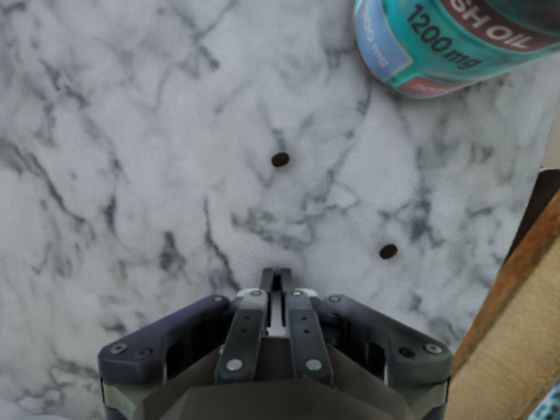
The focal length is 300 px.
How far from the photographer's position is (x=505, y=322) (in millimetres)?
235

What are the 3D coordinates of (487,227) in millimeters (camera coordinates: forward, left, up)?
(191, -133, -11)

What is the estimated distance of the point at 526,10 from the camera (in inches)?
2.95

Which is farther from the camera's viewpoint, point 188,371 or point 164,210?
point 164,210

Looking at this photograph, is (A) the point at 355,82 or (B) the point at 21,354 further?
(B) the point at 21,354

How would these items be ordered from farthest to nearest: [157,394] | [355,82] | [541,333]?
[541,333], [355,82], [157,394]

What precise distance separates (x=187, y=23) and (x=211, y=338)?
0.17 m

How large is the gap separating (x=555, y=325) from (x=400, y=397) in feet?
0.76

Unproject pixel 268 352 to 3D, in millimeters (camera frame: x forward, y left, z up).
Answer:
(111, 4, -52)

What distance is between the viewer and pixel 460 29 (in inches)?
3.70

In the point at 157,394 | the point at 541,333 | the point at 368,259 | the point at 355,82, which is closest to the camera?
the point at 157,394

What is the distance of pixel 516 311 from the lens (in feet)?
0.76

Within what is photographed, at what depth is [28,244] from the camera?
194 mm

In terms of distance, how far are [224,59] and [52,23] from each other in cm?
10.0

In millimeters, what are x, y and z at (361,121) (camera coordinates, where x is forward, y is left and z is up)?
(180, -49, 53)

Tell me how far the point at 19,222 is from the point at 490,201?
30.0cm

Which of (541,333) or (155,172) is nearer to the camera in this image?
(155,172)

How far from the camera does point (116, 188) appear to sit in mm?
187

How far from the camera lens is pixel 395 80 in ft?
0.50

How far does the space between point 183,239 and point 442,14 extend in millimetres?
171

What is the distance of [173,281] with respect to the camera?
7.83 inches

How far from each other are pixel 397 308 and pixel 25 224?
0.817 ft

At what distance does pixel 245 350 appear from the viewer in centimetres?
10.1
